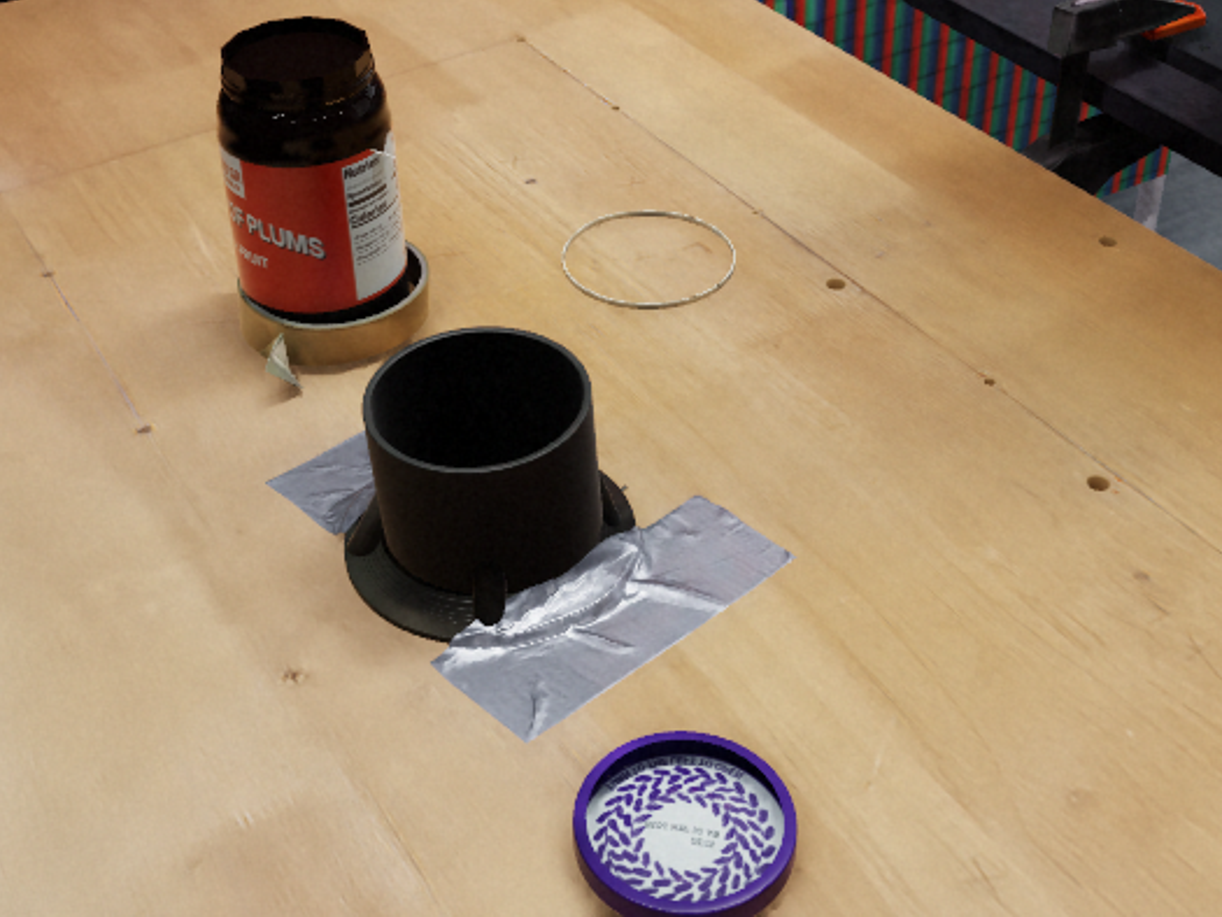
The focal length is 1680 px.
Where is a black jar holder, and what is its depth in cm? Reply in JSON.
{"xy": [527, 480], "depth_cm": 54.9}
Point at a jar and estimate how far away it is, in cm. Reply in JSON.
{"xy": [303, 138], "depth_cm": 64.9}
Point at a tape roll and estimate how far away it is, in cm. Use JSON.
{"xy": [285, 336], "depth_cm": 69.3}
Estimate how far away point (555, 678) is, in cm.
55.3
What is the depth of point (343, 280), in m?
0.69
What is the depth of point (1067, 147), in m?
0.96
